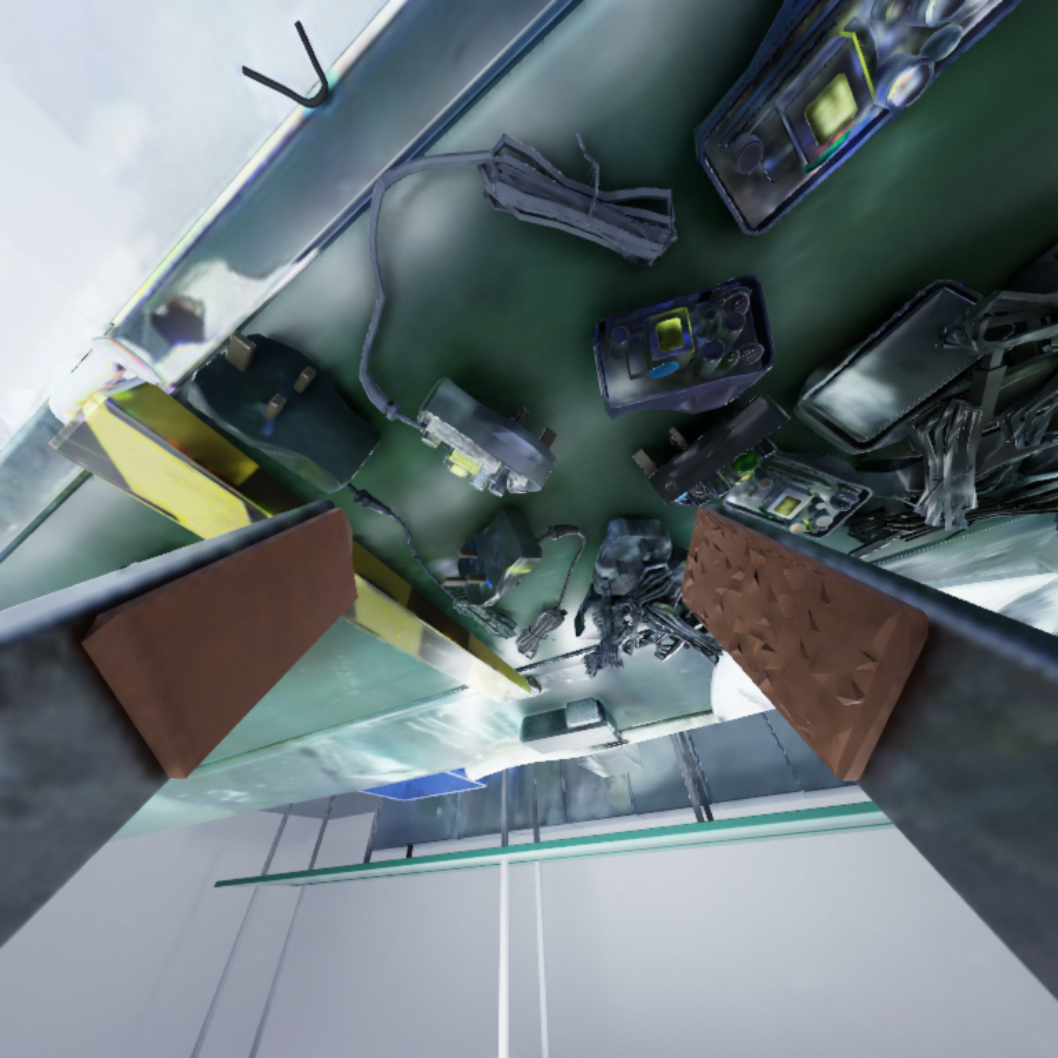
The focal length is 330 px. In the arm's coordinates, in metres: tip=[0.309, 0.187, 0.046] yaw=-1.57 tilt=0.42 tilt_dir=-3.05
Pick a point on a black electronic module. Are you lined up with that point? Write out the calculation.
Black electronic module: pixel (302, 438)
Where the gripper would land: (514, 374)
Gap right in the picture: about -0.106 m
Gap up in the picture: about -0.018 m
Picture right, in the arm's axes = (cos(yaw), sin(yaw)) = (cos(-1.57), sin(-1.57)) = (0.001, -1.000)
Picture up, in the arm's axes = (-sin(yaw), cos(yaw)) = (1.000, 0.001)
Move = gap right * picture right + gap up * picture up = -0.106 * (0.001, -1.000) + (-0.018) * (1.000, 0.001) = (-0.018, 0.106) m
Target = tip + move = (0.309, 0.187) + (-0.018, 0.106) = (0.291, 0.293) m
Length of the move = sqrt((-0.018)^2 + 0.106^2) = 0.108 m
Lined up (within 0.02 m)? 0.108 >= 0.02, so no
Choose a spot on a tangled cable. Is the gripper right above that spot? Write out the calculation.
Tangled cable: pixel (959, 466)
Where the gripper would land: (514, 374)
Gap right in the picture: about 0.238 m
Gap up in the picture: about -0.027 m
Picture right, in the arm's axes = (cos(yaw), sin(yaw)) = (cos(-1.57), sin(-1.57)) = (0.001, -1.000)
Picture up, in the arm's axes = (-sin(yaw), cos(yaw)) = (1.000, 0.001)
Move = gap right * picture right + gap up * picture up = 0.238 * (0.001, -1.000) + (-0.027) * (1.000, 0.001) = (-0.027, -0.238) m
Target = tip + move = (0.309, 0.187) + (-0.027, -0.238) = (0.282, -0.051) m
Length of the move = sqrt((-0.027)^2 + (-0.238)^2) = 0.240 m
Lined up (within 0.02 m)? 0.240 >= 0.02, so no
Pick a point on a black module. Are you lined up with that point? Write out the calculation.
Black module: pixel (710, 353)
Where the gripper would land: (514, 374)
Gap right in the picture: about 0.081 m
Gap up in the picture: about 0.026 m
Picture right, in the arm's axes = (cos(yaw), sin(yaw)) = (cos(-1.57), sin(-1.57)) = (0.001, -1.000)
Picture up, in the arm's axes = (-sin(yaw), cos(yaw)) = (1.000, 0.001)
Move = gap right * picture right + gap up * picture up = 0.081 * (0.001, -1.000) + 0.026 * (1.000, 0.001) = (0.026, -0.081) m
Target = tip + move = (0.309, 0.187) + (0.026, -0.081) = (0.335, 0.106) m
Length of the move = sqrt(0.026^2 + (-0.081)^2) = 0.085 m
Lined up (within 0.02 m)? 0.085 >= 0.02, so no
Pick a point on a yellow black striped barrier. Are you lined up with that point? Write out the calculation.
Yellow black striped barrier: pixel (137, 415)
Where the gripper would land: (514, 374)
Gap right in the picture: about -0.188 m
Gap up in the picture: about -0.011 m
Picture right, in the arm's axes = (cos(yaw), sin(yaw)) = (cos(-1.57), sin(-1.57)) = (0.001, -1.000)
Picture up, in the arm's axes = (-sin(yaw), cos(yaw)) = (1.000, 0.001)
Move = gap right * picture right + gap up * picture up = -0.188 * (0.001, -1.000) + (-0.011) * (1.000, 0.001) = (-0.011, 0.188) m
Target = tip + move = (0.309, 0.187) + (-0.011, 0.188) = (0.298, 0.375) m
Length of the move = sqrt((-0.011)^2 + 0.188^2) = 0.188 m
Lined up (within 0.02 m)? 0.188 >= 0.02, so no
